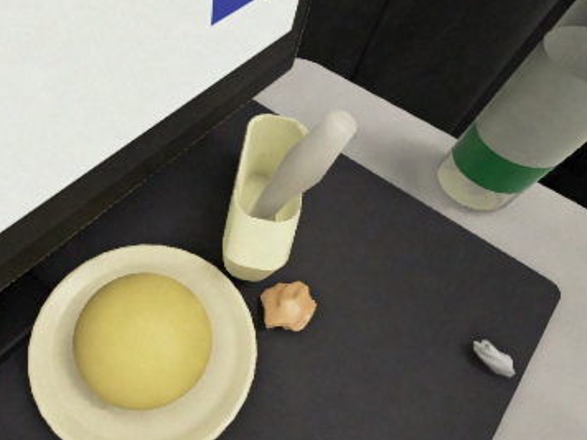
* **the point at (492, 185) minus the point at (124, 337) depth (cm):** 17.7
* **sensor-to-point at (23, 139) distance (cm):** 11.3
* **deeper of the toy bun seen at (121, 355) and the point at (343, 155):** point at (343, 155)
